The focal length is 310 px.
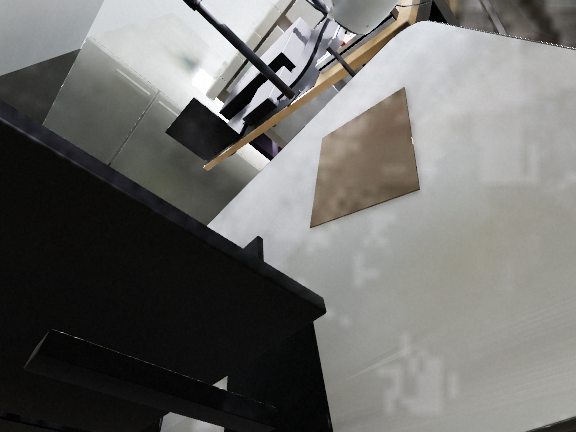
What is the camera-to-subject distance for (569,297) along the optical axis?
0.889ft

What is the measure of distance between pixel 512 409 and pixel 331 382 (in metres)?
0.19

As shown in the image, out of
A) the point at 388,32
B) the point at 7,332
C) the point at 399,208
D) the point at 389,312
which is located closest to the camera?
the point at 7,332

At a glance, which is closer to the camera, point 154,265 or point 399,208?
point 154,265

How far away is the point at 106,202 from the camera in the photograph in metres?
0.20

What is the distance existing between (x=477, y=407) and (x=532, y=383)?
0.154ft

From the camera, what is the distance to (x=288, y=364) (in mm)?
441

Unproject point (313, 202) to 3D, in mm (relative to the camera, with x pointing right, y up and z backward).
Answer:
(50, 28, -637)

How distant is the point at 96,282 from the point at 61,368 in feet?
0.34

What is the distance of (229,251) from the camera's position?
0.24m

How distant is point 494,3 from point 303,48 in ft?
2.44

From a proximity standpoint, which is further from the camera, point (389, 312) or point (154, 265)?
point (389, 312)

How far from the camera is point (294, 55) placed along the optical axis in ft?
4.50

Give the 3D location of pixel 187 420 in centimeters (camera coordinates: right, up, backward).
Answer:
(-18.6, -37.5, -55.4)

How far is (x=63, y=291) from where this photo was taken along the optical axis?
0.25 meters

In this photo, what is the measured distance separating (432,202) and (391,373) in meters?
0.22

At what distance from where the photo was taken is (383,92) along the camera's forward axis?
67.8 centimetres

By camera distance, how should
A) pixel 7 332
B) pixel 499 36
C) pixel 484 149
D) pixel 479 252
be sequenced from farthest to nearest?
pixel 499 36, pixel 484 149, pixel 479 252, pixel 7 332

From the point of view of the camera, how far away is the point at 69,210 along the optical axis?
0.664 feet

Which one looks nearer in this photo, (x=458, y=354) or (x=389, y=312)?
(x=458, y=354)

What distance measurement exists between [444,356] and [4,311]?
41.1cm

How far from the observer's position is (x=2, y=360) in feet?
0.98

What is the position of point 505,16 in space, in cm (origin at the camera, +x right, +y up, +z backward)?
(83.3, 77.0, -124.9)
